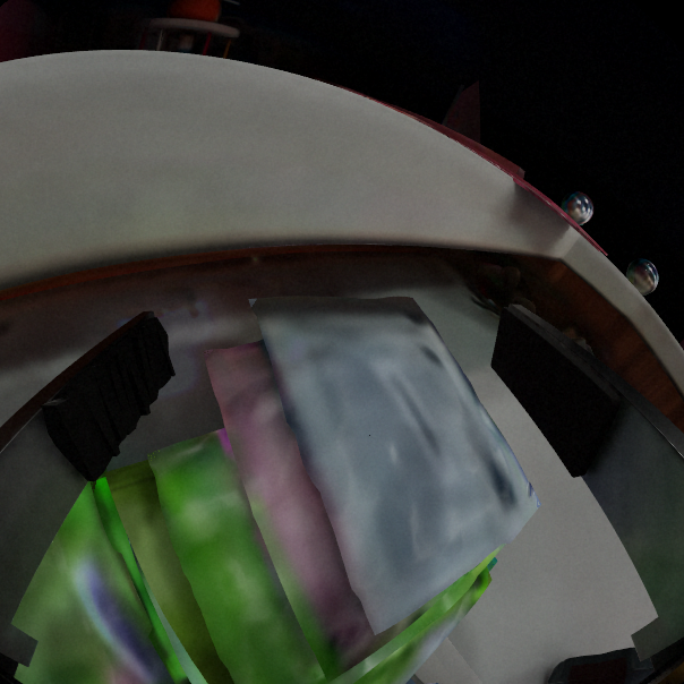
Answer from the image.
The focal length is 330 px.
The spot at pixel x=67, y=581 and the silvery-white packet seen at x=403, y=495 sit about four inches from each other.
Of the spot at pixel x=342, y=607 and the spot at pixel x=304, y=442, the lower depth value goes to the spot at pixel x=342, y=607.
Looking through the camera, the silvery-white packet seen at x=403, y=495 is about three inches away.
